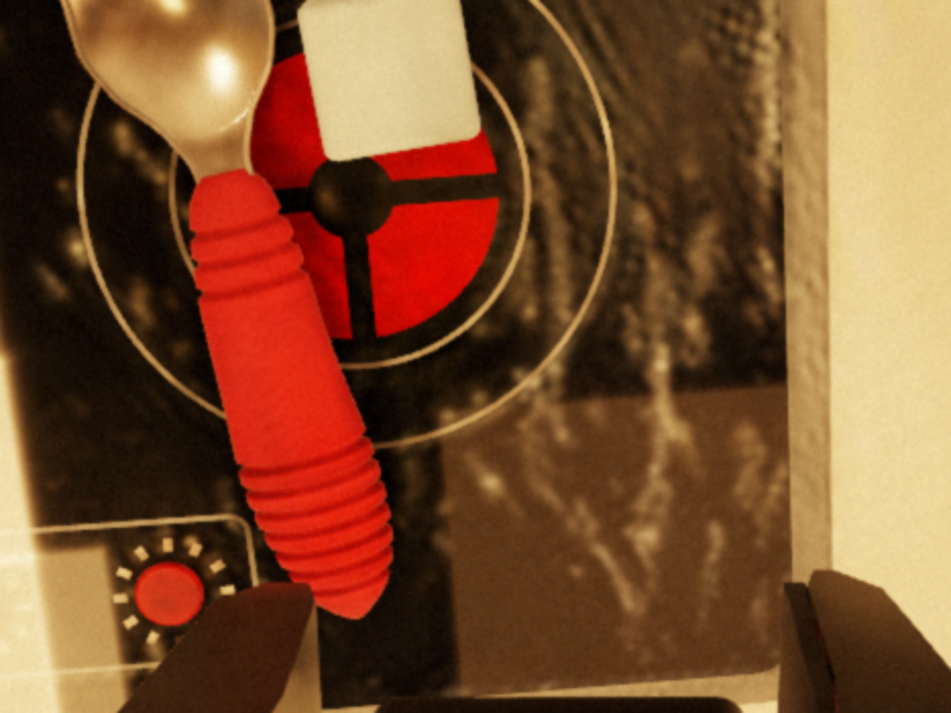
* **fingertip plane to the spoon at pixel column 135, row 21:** 9.4 centimeters
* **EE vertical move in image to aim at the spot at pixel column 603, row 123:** Up
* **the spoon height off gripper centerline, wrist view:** Up by 5.8 centimeters
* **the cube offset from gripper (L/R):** Left by 2.4 centimeters
